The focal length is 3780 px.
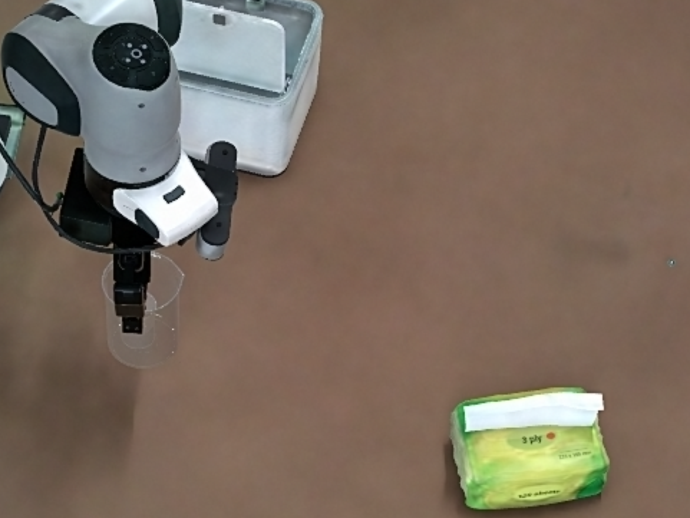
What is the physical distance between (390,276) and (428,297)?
46 millimetres

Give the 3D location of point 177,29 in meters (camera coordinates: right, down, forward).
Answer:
(-0.153, -0.209, 3.440)

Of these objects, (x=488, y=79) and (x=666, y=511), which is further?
(x=488, y=79)

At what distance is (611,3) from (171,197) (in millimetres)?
781

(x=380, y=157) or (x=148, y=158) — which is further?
(x=380, y=157)

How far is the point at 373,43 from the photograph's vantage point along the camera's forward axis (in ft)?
13.034

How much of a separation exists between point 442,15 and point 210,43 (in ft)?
1.166

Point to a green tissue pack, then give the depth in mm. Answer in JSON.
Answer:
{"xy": [567, 452], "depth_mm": 3569}

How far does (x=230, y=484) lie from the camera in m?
3.608

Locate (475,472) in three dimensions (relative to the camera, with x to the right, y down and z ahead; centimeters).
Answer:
(12.3, 20.1, 355.7)

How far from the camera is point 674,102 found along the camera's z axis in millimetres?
3928

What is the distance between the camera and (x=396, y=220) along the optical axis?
12.534 ft

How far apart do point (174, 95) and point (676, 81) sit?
785 mm

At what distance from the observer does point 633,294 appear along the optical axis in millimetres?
3765

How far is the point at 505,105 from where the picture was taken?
392.1 centimetres

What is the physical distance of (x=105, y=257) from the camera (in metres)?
3.782

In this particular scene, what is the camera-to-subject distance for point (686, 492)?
142.20 inches

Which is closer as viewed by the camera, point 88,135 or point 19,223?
point 88,135
